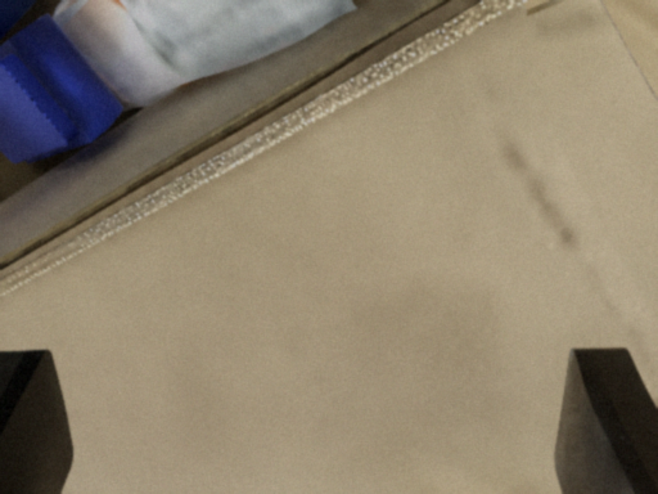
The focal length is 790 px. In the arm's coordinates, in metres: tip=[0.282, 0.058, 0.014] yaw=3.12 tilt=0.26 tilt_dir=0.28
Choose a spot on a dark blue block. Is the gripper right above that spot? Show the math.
Dark blue block: at (46, 103)
Where the gripper would land: (359, 268)
Offset right in the image ≈ -0.096 m
Offset up in the image ≈ -0.002 m
Image right, in the arm's axes = (cos(yaw), sin(yaw)) = (cos(3.12), sin(3.12)) = (-1.000, 0.022)
Image up, in the arm's axes = (-sin(yaw), cos(yaw)) = (-0.022, -1.000)
Move = offset right · image right + offset up · image up = -0.096 · (-1.000, 0.022) + (-0.002) · (-0.022, -1.000) = (0.096, 0.000) m
Goal = tip + move = (0.282, 0.058) + (0.096, 0.000) = (0.378, 0.058) m
Distance to move = √(0.096² + 0.000²) = 0.096 m
Lined up (within 0.02 m)? 0.096 ≥ 0.02, so no
